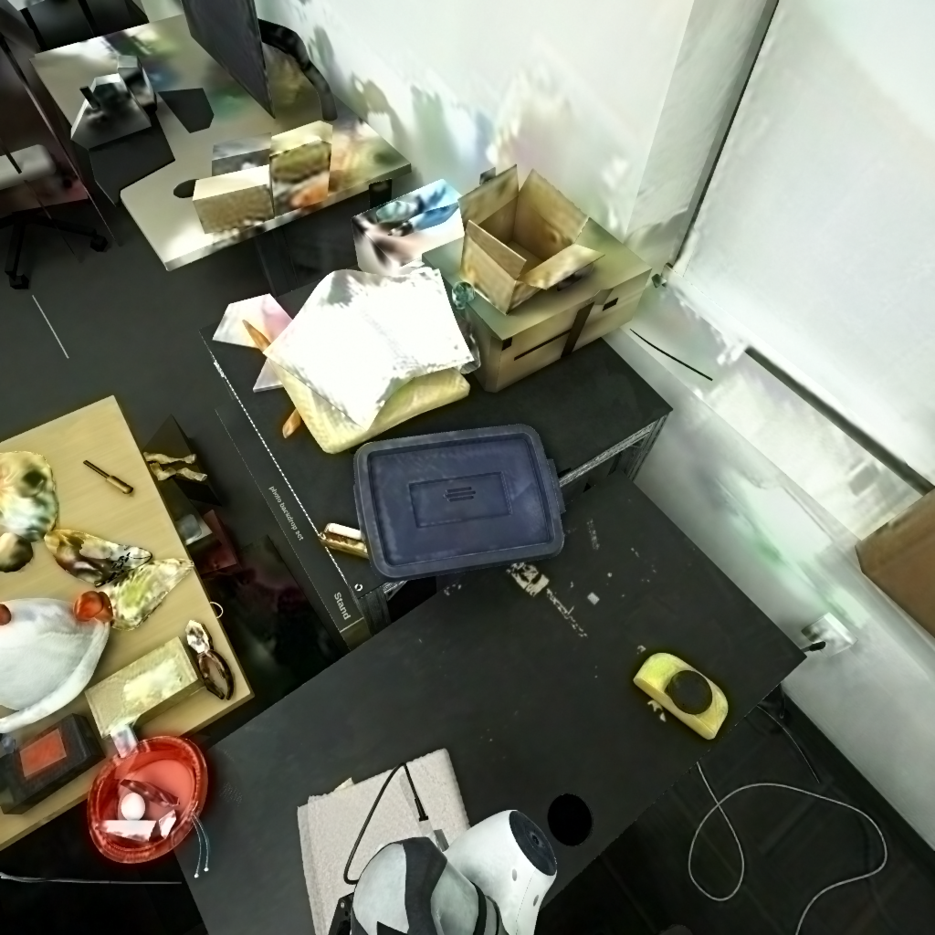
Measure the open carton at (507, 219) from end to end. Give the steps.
True size ~ 24.4 cm
Opposite edges: (480, 174), (549, 288)
Size in pixels = sqrt((549 - 480)**2 + (288 - 174)**2) = 133 px
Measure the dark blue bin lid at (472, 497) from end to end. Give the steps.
True size ~ 39.4 cm
Opposite edges: (358, 516), (559, 484)
Size in pixels = sqrt((559 - 358)**2 + (516 - 484)**2) = 204 px
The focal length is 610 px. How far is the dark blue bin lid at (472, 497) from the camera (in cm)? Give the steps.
Distance from the camera = focal length * true size / size in pixels = 610 * 39.4 / 204 = 117.8 cm
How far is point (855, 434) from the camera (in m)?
1.356
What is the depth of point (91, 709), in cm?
98.7
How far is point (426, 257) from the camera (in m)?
1.289
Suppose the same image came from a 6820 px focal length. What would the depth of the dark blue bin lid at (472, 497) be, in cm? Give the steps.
Distance from the camera = focal length * true size / size in pixels = 6820 * 39.4 / 204 = 1317.2 cm
